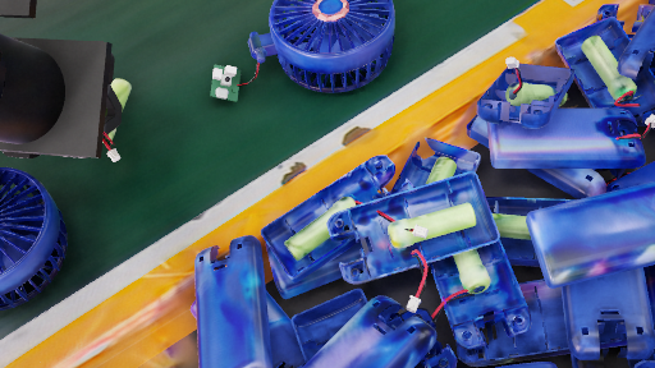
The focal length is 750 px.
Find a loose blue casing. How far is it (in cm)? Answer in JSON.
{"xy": [458, 276], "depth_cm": 43.4}
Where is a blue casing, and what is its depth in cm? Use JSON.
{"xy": [586, 146], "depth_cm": 44.0}
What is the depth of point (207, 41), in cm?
57.8
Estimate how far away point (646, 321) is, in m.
0.378
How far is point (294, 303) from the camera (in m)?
0.454
